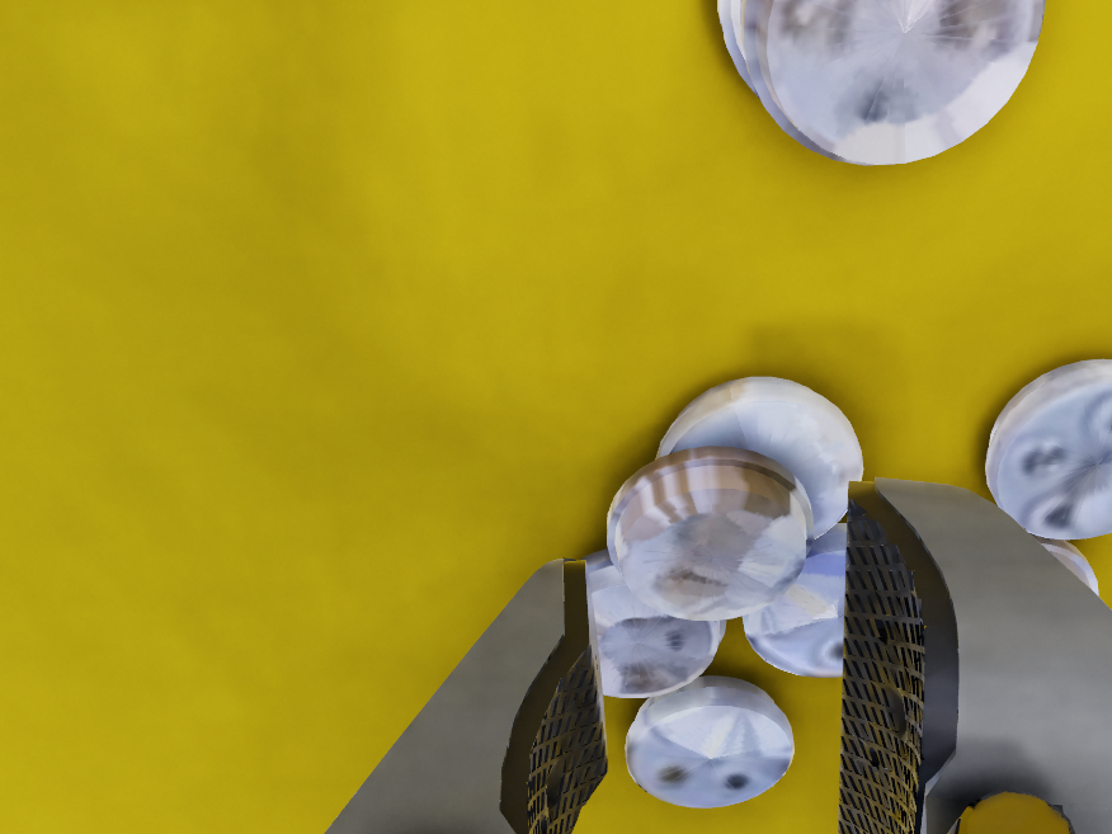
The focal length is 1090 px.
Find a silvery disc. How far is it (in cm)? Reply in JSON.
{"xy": [675, 559], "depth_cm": 13.3}
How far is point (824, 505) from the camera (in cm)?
13.8
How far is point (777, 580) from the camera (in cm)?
13.6
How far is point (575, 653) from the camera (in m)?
0.109
